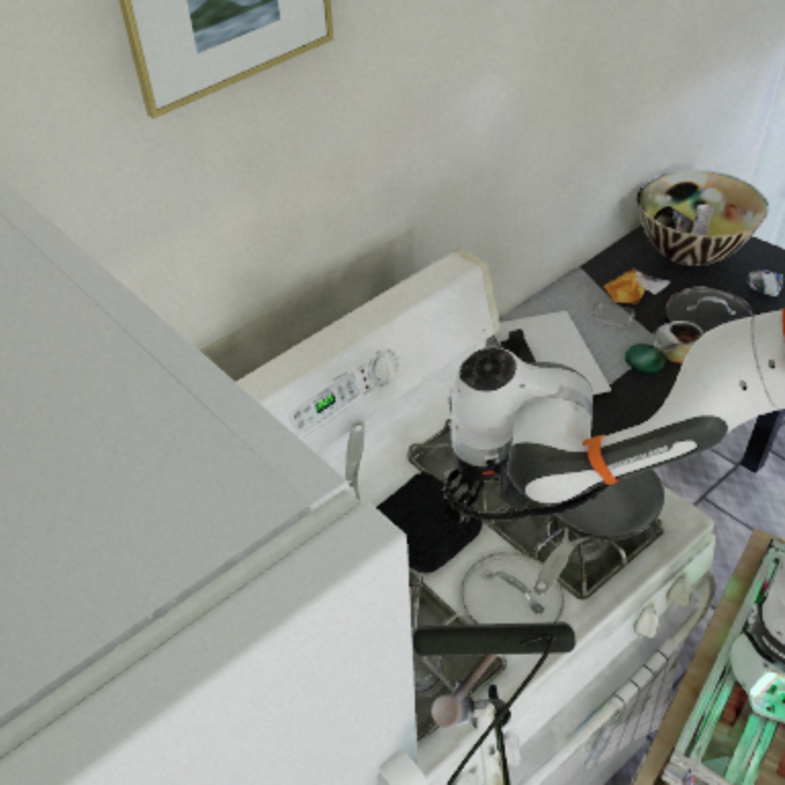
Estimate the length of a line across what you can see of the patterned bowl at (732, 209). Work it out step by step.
Physical span ≈ 30.5 cm
Opposite edges: (639, 217), (766, 217)
Apparent span = 766 − 639 = 127 px
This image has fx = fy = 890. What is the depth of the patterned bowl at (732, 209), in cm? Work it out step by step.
Distance = focal length × physical span / apparent span = 890 × 30.5 / 127 = 213.7 cm
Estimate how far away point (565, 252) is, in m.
2.307
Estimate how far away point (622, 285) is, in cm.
221.9
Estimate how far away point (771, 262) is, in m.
2.314
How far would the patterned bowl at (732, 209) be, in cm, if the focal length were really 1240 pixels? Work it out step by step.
Distance = focal length × physical span / apparent span = 1240 × 30.5 / 127 = 297.8 cm
